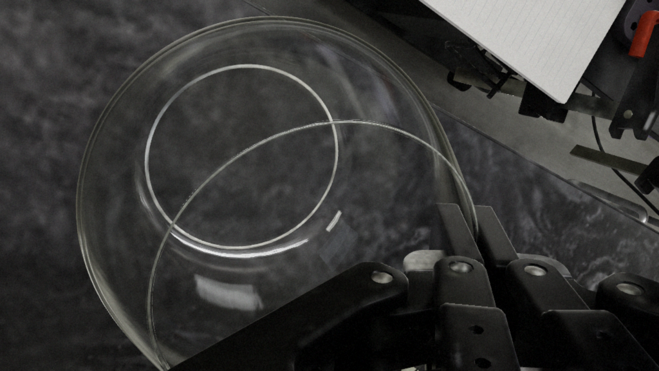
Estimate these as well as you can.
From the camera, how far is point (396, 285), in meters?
0.118 meters.
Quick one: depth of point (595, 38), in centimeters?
46.8 centimeters.
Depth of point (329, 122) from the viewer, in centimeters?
12.5 centimeters.
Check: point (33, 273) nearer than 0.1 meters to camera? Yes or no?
No.
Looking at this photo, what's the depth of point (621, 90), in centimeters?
51.0 centimeters.
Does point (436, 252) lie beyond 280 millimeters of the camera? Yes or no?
No.
